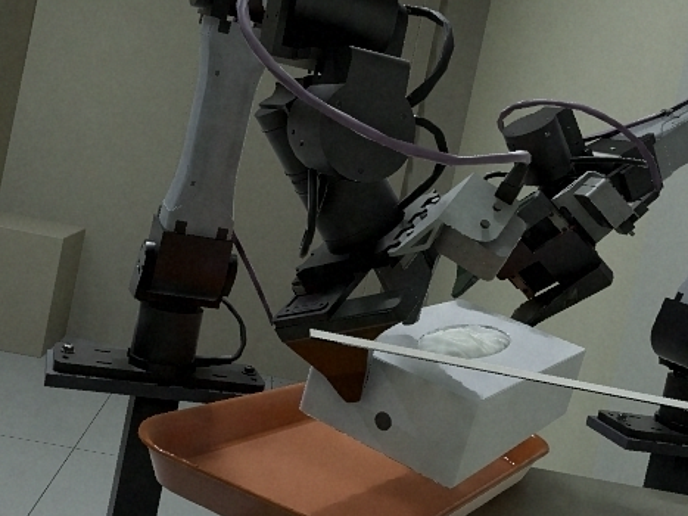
Would point x=311, y=497 be more than 40 cm from the camera in this shot? Answer yes or no. Yes.
how far apart point x=559, y=499 and point x=647, y=356
Give it in cm. Digits only. 108.9
Point x=229, y=460 and point x=397, y=3: which of them is farther from the lens? point x=229, y=460
